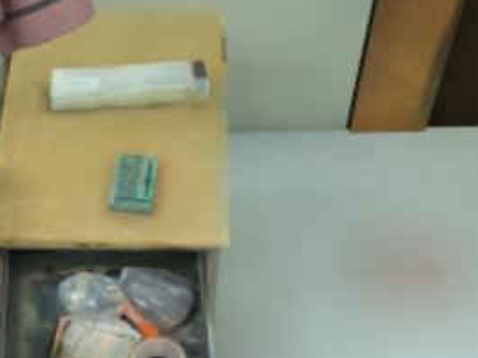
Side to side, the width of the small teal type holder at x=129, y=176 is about 7 centimetres.
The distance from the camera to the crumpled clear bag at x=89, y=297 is 150 centimetres.
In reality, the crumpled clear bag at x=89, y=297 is 11 centimetres wide.
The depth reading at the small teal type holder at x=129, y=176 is 152 centimetres.
